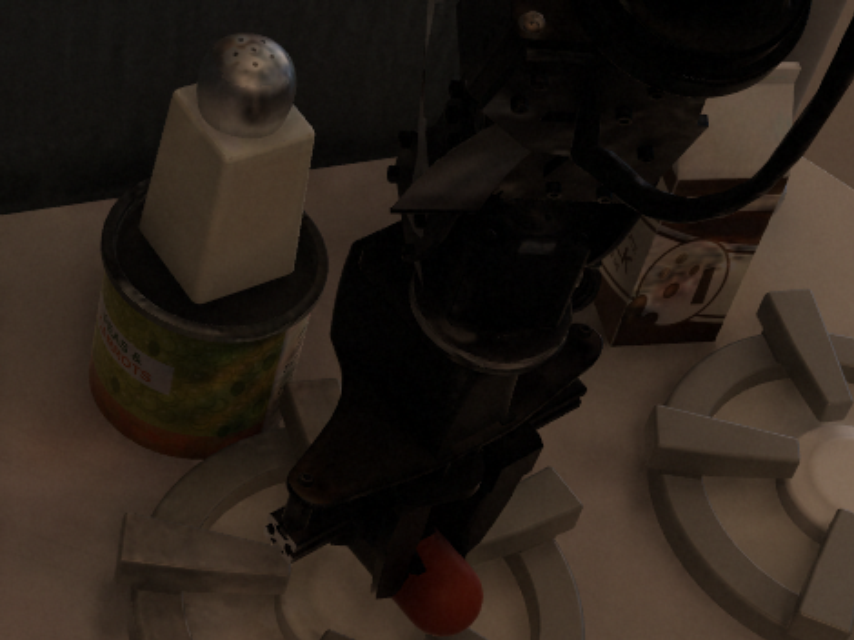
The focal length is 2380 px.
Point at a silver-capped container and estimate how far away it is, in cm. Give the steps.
Position in the image: (242, 168)
Opposite edges: (156, 157), (306, 181)
Size in pixels = √((306 - 156)² + (181 - 157)²) = 152 px
Physical size ≈ 4.2 cm
Distance from the camera = focal length · physical size / size in pixels = 2380 · 4.2 / 152 = 65.8 cm
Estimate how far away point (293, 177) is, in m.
0.648
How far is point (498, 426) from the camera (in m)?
0.604
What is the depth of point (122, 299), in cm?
66.8
